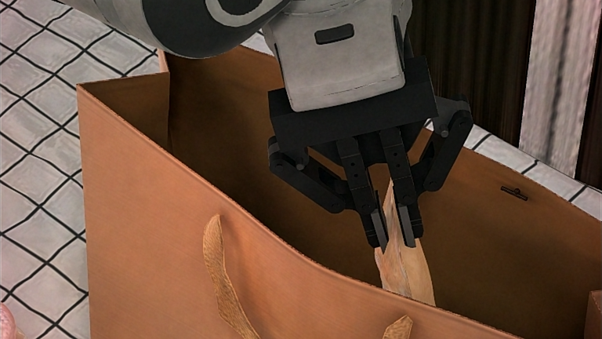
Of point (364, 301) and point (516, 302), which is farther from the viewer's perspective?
point (516, 302)

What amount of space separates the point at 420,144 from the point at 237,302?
6.23 inches

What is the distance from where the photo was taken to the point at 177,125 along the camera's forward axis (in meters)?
1.328

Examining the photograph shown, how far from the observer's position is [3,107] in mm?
1552

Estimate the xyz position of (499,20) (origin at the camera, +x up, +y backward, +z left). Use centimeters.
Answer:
(14.7, -179.7, -19.7)

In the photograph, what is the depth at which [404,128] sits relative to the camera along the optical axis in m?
1.086

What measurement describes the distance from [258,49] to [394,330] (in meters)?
0.549

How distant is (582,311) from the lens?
118.2 centimetres

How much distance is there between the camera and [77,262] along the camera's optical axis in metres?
1.445

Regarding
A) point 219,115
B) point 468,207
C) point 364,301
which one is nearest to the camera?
point 364,301

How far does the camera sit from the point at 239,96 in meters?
1.262

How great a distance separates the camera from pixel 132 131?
118.5 cm

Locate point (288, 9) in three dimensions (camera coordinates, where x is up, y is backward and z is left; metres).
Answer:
(0.088, -0.997, 0.007)

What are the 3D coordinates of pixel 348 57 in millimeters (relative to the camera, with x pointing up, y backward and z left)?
(60, -973, -25)

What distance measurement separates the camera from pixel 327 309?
114.6 centimetres

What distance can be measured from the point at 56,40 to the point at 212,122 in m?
0.353

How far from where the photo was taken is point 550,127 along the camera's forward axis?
1.856 meters

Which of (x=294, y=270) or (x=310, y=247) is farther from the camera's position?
(x=310, y=247)

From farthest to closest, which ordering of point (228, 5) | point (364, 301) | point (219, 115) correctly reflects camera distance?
point (219, 115)
point (364, 301)
point (228, 5)

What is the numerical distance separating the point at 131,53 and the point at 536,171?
0.373 metres

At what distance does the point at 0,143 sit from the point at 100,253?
10.77 inches

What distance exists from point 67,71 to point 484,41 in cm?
47.4
